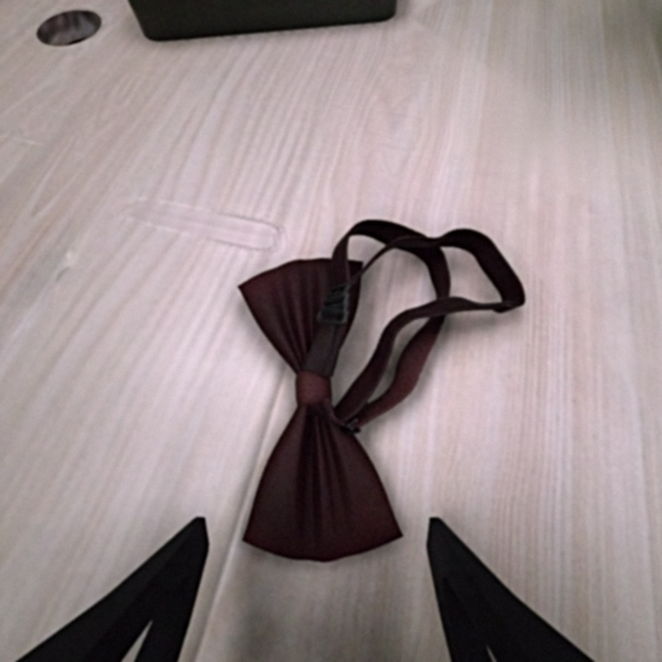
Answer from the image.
(1) Align with the spot at (117, 43): left or right? Tell me briefly.
Solution: Left.
(2) How far ahead along the tool axis is the dark red bow tie near (305, 316) from the TCP? Tell me briefly.
Solution: 54mm from the fingertips.
(3) camera image wise should i go up or down to be aiming at the dark red bow tie near (305, 316)
Answer in a sentence.
Solution: Move up in the image.
(4) Work out how much the end effector should move sideways and vertically to point at the spot at (448, 166). Answer in a sentence.
Solution: I'd say 75mm to the right and 132mm up.
(5) Which gripper-frame move puts the fingers right at the spot at (398, 8)? Answer in a sentence.
Solution: Go 59mm to the right, 266mm up and 237mm forward.
